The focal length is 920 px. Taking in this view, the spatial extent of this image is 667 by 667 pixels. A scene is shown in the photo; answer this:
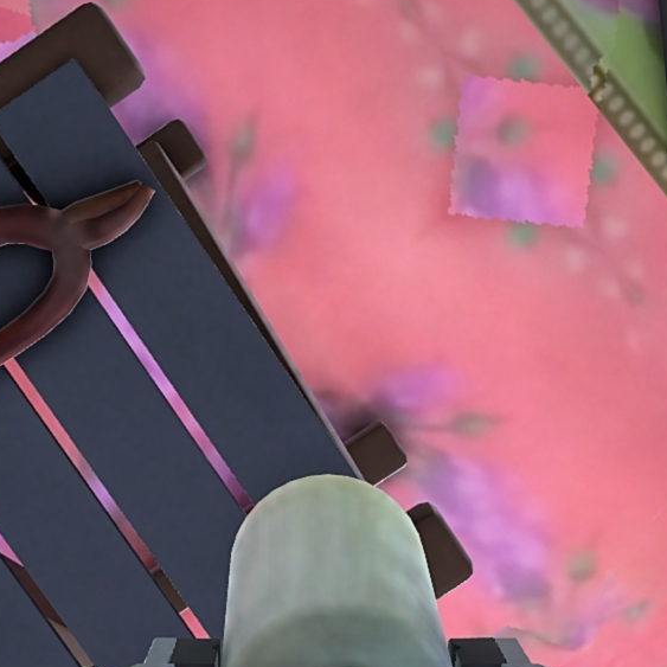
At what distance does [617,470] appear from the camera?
573 mm

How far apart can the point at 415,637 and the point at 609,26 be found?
1.566ft

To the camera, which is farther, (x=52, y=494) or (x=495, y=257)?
(x=495, y=257)

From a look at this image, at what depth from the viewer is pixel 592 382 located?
0.570 meters

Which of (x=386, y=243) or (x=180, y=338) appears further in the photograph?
(x=386, y=243)

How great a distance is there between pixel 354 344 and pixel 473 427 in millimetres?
89

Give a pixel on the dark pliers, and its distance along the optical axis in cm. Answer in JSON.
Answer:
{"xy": [18, 225], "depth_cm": 30.8}

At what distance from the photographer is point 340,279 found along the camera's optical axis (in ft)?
1.844

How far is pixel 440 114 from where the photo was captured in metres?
0.559

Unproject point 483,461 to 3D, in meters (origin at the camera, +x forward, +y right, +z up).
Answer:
(0.570, 0.093, -0.079)

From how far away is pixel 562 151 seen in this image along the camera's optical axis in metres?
0.563

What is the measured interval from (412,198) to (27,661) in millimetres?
347

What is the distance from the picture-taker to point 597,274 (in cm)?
56.7

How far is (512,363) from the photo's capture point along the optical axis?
1.862 feet

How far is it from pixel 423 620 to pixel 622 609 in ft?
1.449

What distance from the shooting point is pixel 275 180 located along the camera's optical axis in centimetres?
55.8

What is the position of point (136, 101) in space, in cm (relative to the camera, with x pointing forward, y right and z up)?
(55.3, -11.7, 13.8)

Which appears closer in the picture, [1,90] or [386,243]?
[1,90]
